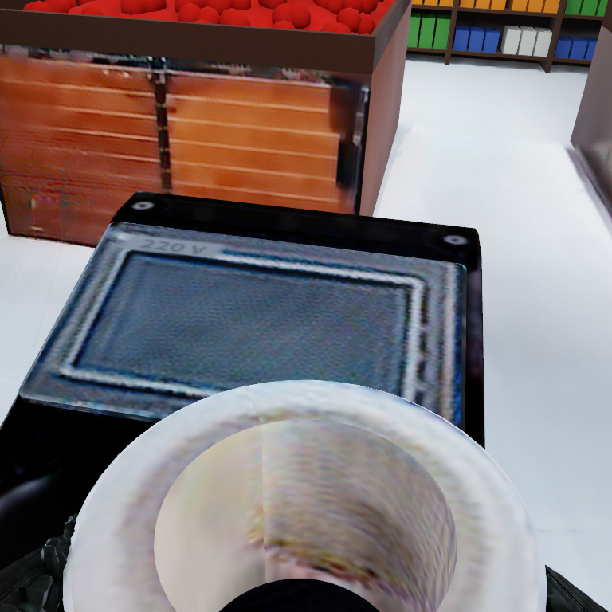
Distance from camera to the point at (57, 475) minus distance to the white tape roll near (262, 449): what is it?

9.2 cm

Distance from camera to the point at (225, 309) minus distance to the point at (218, 516): what is it?

12.2 cm

How far is the point at (218, 516) to the white tape roll near (262, 449)?

1.3 cm

please estimate depth for the point at (219, 575)

10.9 cm

Work out how far the point at (225, 309) is from the point at (57, 475).

7.6 cm

the depth at the point at (244, 525)?

10.7 cm

Tell me the distance from the viewpoint to the point at (429, 448).

9.3 cm

